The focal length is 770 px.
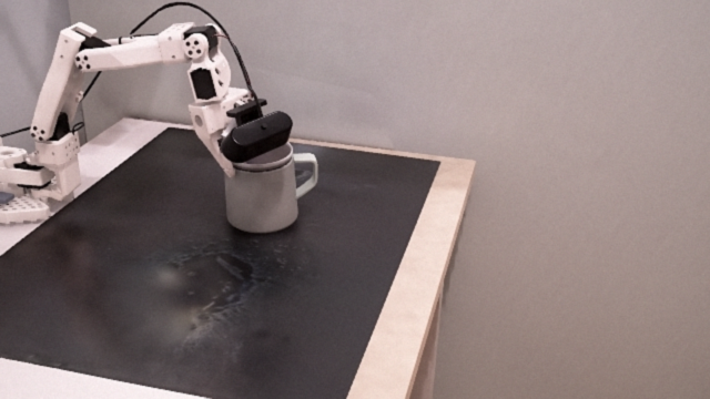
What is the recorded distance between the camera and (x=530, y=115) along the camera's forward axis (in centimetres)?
115.2

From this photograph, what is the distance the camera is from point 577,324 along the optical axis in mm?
1289

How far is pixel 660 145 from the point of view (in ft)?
3.697

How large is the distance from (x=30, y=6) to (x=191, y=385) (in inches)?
28.89

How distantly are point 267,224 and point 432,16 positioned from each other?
0.405 meters

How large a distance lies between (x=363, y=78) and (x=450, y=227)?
1.026 ft

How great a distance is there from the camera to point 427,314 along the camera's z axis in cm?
82.6

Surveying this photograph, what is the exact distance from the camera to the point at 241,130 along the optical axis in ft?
2.748

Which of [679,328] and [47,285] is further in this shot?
[679,328]

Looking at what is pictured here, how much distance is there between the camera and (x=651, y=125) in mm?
1117

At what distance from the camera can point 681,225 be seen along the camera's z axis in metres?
1.172

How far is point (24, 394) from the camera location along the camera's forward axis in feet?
2.279

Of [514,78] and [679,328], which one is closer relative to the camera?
[514,78]

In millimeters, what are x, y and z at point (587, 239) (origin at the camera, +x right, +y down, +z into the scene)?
(368, 64, 1218)

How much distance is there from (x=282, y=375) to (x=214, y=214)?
341mm

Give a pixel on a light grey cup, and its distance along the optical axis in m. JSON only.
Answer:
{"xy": [251, 205], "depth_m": 0.948}

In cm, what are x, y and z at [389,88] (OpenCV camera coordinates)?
(5.4, -17.2, 118.5)

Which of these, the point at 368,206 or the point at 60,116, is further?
the point at 368,206
